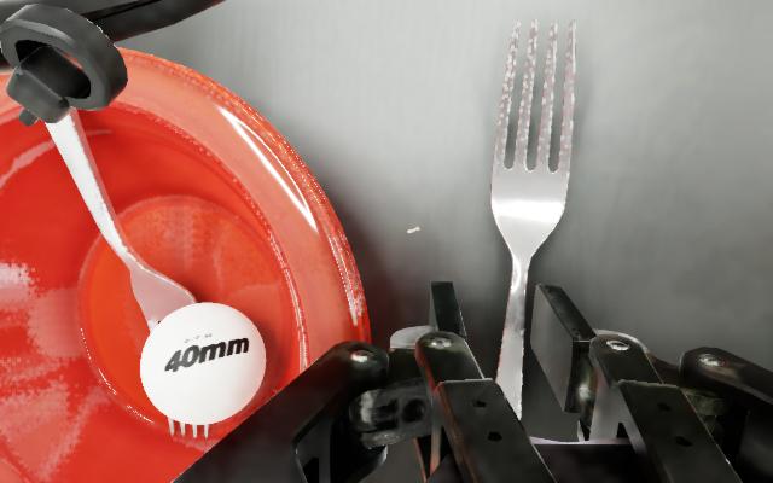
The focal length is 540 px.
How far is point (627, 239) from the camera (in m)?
0.173
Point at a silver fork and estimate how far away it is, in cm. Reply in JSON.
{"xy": [145, 279], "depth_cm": 18.8}
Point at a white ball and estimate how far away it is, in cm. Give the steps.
Pixel: (216, 349)
Edge pixels: (160, 321), (245, 405)
Apparent span = √((245 − 160)² + (405 − 321)²) = 120 px
Actual span ≈ 3.8 cm
Distance = focal length × actual span ÷ apparent span = 540 × 3.8 ÷ 120 = 17.1 cm
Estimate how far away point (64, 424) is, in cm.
20.5
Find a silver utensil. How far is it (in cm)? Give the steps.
Pixel: (518, 202)
Edge pixels: (493, 214), (558, 220)
Apparent span = √((558 − 493)² + (220 − 214)²) = 65 px
Actual span ≈ 2.1 cm
Distance = focal length × actual span ÷ apparent span = 540 × 2.1 ÷ 65 = 17.4 cm
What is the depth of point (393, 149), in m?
0.190
